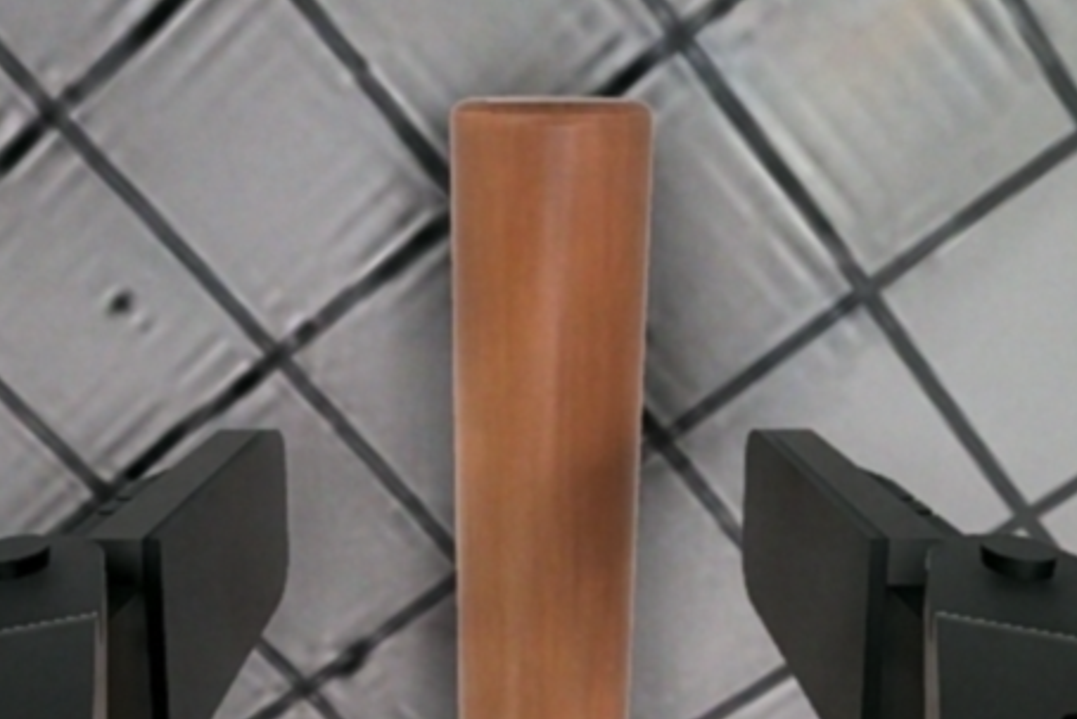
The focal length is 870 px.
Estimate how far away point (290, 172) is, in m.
0.13
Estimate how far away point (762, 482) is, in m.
0.10
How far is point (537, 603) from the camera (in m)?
0.12
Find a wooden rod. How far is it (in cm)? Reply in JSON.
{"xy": [534, 297], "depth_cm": 10.5}
